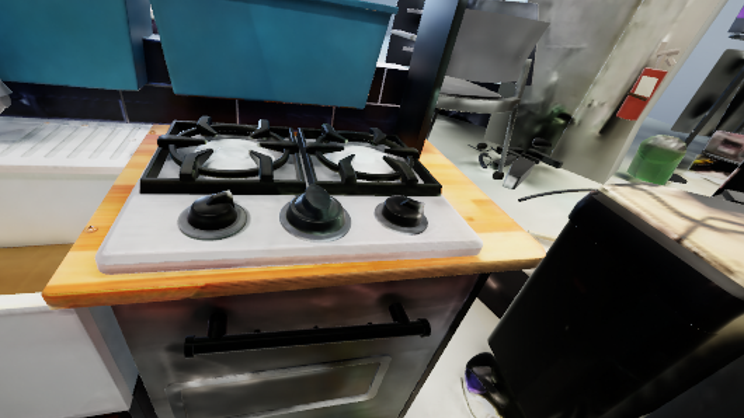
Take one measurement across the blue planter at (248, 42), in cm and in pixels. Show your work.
Actual span ≈ 23.9 cm
Edges: (157, 27), (376, 65)
Span in pixels = √((376 - 157)² + (65 - 27)²) = 222 px
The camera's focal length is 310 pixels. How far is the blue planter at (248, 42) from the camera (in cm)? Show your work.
Depth = focal length · actual span / span in pixels = 310 · 23.9 / 222 = 33.4 cm
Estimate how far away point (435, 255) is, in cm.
26.0
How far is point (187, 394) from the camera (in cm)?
32.1
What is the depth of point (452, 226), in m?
0.282
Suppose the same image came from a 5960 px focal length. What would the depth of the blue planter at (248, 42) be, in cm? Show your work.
Depth = focal length · actual span / span in pixels = 5960 · 23.9 / 222 = 641.6 cm
